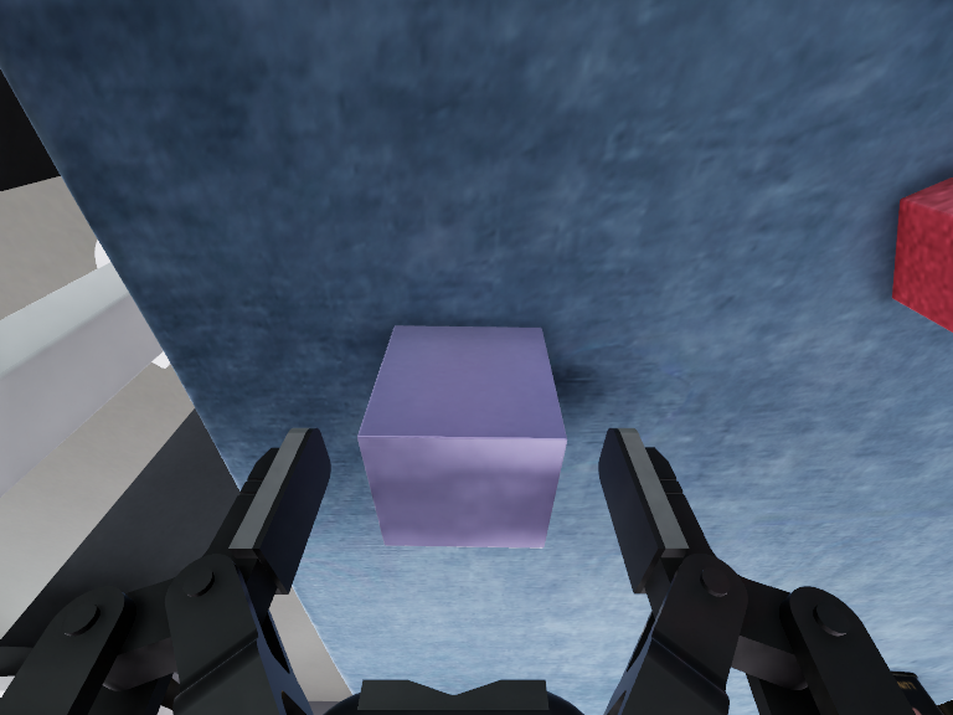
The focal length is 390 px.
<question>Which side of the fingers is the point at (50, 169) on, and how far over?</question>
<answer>Left by 0.239 m</answer>
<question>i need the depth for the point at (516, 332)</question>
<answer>0.130 m</answer>
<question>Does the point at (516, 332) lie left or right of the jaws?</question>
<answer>Right</answer>
